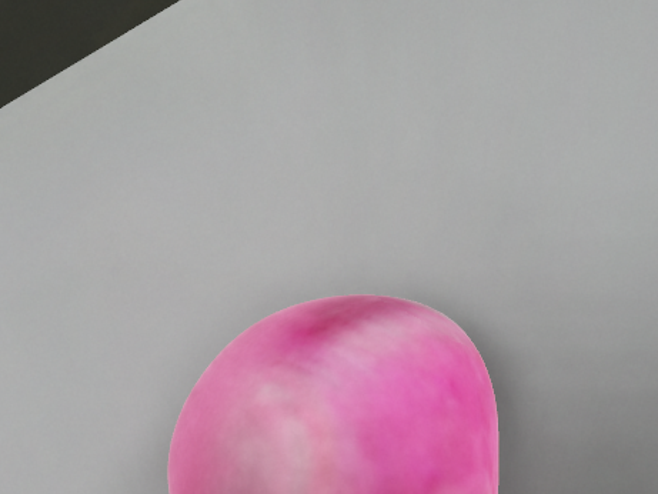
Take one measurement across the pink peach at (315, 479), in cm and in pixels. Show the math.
Physical size: about 6.5 cm
Edge pixels: (168, 479), (497, 479)
Size in pixels = 497 - 168 = 329 px
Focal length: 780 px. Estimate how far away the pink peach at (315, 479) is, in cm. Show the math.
Depth = focal length * physical size / size in pixels = 780 * 6.5 / 329 = 15.4 cm
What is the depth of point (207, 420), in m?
0.154
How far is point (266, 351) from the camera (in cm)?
15.8
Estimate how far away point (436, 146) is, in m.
0.231
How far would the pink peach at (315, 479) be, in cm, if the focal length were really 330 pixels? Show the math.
Depth = focal length * physical size / size in pixels = 330 * 6.5 / 329 = 6.5 cm
